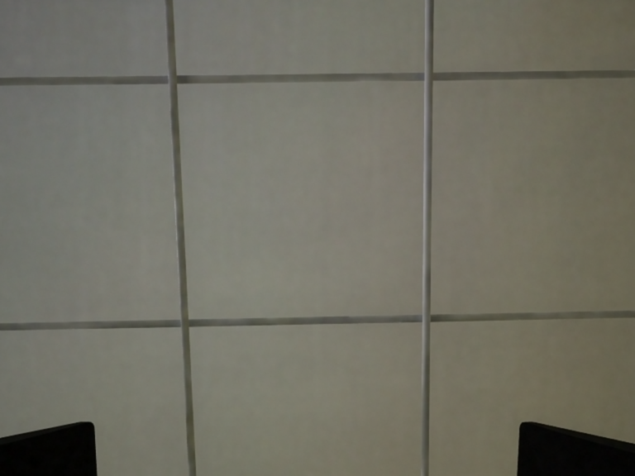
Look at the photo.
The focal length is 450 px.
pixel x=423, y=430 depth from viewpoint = 96 mm.
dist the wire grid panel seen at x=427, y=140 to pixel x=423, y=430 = 61 mm.
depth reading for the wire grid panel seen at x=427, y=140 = 89 mm.
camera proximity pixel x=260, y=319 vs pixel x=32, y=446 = Pixel x=32, y=446.
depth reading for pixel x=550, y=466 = 81 mm.
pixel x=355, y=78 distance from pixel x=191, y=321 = 61 mm.
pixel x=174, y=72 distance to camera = 87 mm.
